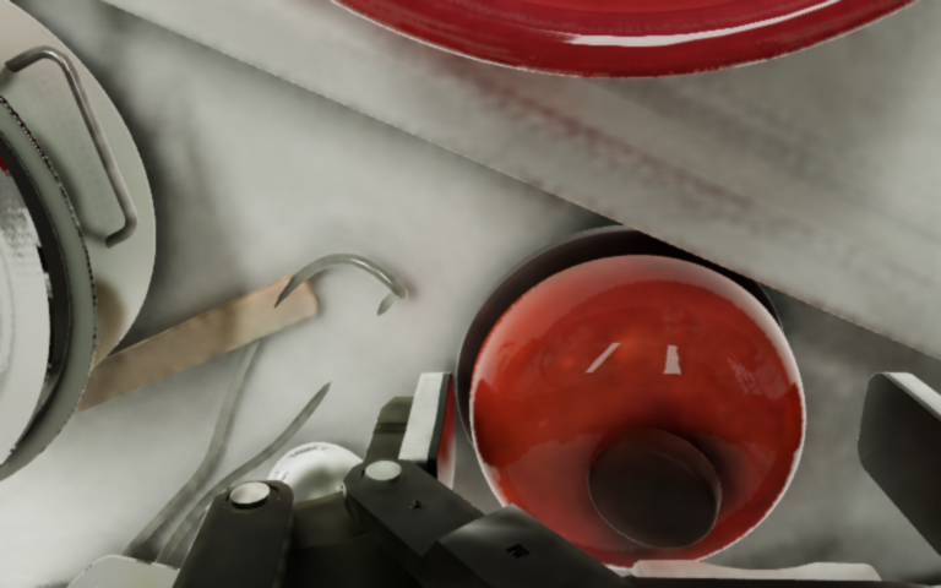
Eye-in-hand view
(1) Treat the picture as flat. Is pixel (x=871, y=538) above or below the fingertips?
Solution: Below.
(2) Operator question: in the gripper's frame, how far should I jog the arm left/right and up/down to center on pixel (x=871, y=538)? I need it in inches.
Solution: Right: 2.4 inches / down: 1.7 inches.
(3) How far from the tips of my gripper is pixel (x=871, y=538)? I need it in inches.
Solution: 3.0 inches.
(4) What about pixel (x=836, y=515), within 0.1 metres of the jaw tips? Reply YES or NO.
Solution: YES.
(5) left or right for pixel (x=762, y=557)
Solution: Right.
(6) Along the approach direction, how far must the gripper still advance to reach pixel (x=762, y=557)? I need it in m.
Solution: 0.008 metres.
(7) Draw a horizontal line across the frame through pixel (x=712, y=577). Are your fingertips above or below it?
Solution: Above.
